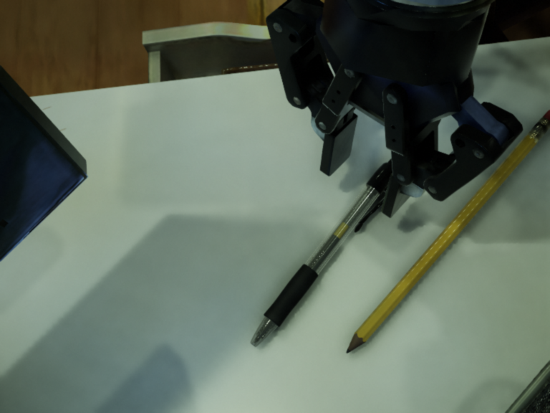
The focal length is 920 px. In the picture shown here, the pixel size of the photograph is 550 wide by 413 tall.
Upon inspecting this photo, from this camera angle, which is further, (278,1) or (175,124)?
(278,1)

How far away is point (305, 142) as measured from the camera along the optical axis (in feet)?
1.875

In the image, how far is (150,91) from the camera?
0.603 meters

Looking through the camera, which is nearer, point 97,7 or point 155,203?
point 155,203

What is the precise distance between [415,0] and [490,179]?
0.671 ft

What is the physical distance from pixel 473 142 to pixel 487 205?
0.123 metres

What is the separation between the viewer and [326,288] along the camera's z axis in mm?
537

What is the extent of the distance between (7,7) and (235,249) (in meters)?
1.154

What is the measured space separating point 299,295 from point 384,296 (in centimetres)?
4.9

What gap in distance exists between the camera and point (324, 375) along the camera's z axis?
0.519m

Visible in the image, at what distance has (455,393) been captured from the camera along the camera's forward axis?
504 mm

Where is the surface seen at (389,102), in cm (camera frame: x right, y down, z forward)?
(5.5, -5.0, 43.8)

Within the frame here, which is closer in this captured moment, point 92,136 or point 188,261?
point 188,261

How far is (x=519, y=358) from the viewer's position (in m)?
0.505

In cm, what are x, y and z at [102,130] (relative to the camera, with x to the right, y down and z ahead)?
(-11.2, -4.9, 59.8)

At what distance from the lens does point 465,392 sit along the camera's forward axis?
0.503 metres

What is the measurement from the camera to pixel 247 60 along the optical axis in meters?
0.966
